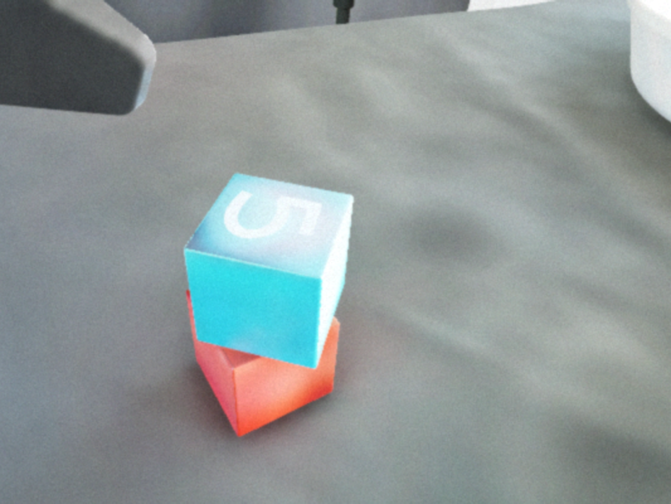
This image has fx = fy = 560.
- further back: the cyan block near (267, 242) or the spot at (69, 276): the spot at (69, 276)
- the spot at (568, 349) range from camera: 18.1 cm
- camera-to-spot at (335, 413) distance: 15.8 cm
